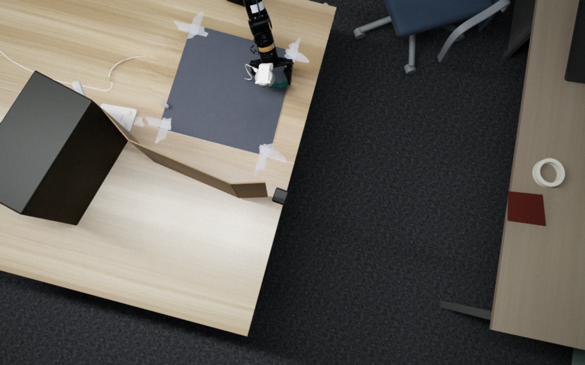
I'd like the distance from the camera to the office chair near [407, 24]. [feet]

7.0 feet

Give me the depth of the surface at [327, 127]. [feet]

8.2 feet

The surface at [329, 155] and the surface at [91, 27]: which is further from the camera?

The surface at [329, 155]

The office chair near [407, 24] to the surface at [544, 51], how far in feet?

1.9 feet

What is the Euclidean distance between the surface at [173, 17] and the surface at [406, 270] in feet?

5.0 feet

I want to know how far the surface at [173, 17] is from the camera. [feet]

6.0 feet

